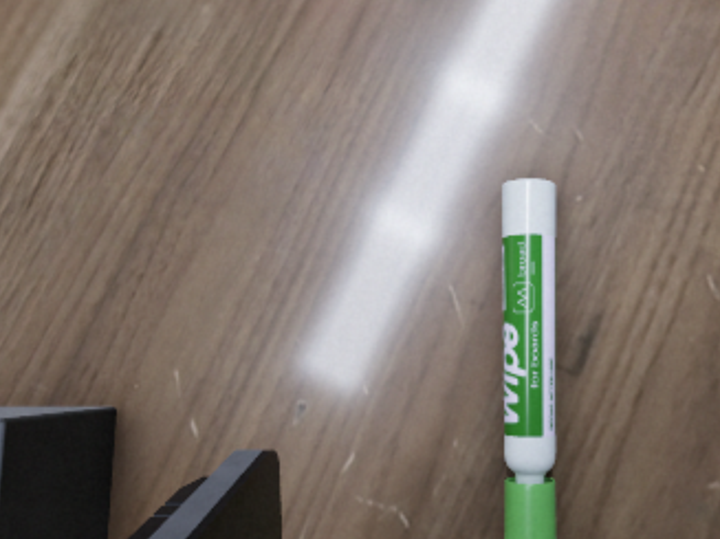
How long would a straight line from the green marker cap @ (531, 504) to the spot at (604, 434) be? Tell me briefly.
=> Approximately 36 millimeters.
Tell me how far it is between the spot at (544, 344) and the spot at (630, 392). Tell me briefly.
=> approx 38 millimeters
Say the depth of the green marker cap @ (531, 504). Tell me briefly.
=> That's 207 millimeters.
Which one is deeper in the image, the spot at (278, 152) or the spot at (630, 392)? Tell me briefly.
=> I'd go with the spot at (278, 152).
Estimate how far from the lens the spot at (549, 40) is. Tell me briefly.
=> 243 millimeters from the camera.
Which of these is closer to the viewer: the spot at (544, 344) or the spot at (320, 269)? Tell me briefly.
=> The spot at (544, 344) is nearer the lens.
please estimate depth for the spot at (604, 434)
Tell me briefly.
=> About 221 millimeters from the camera.
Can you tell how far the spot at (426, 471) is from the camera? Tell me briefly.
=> Roughly 231 millimeters from the viewpoint.
